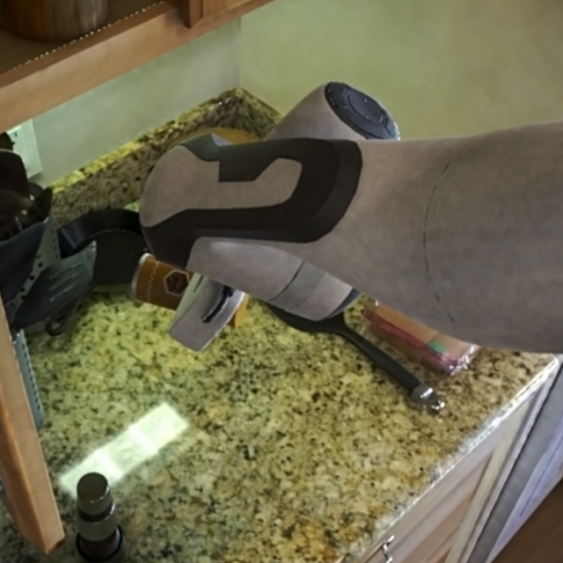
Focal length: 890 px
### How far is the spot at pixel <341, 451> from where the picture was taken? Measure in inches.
43.7 in

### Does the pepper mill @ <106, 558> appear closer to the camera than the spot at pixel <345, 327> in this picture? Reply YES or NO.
YES

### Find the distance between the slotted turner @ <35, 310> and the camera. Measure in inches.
37.2 in

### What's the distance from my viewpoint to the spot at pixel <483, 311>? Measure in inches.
15.9 in

